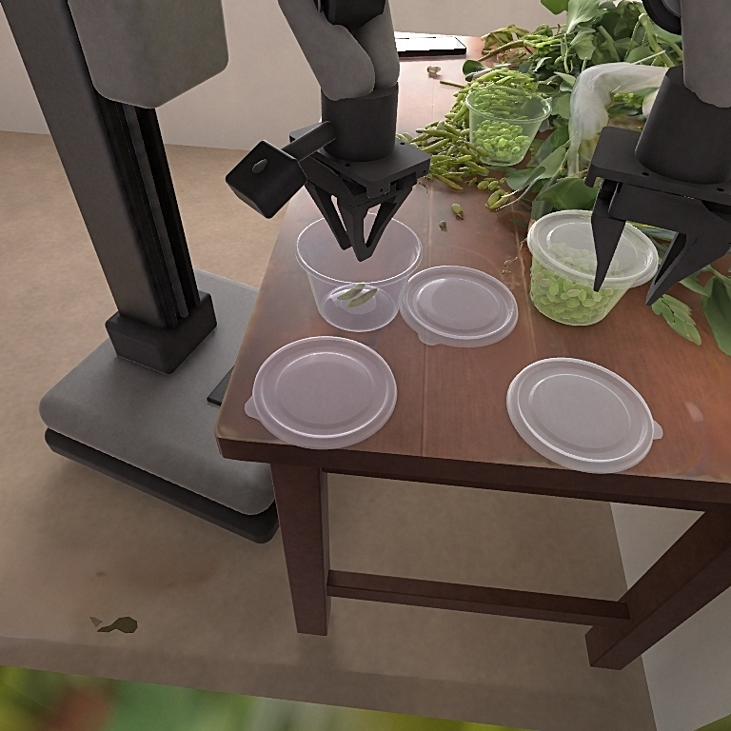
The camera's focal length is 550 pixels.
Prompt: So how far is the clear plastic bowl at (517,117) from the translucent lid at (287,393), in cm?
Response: 58.0

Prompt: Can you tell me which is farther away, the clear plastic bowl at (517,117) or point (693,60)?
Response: clear plastic bowl at (517,117)

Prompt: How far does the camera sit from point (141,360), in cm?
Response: 101.5

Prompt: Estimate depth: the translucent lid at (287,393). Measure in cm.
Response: 46.6

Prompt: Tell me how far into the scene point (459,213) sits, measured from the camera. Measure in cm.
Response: 67.4

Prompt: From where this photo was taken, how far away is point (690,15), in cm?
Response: 25.7

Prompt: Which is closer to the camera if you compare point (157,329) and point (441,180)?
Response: point (441,180)

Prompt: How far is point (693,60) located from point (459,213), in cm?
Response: 40.5

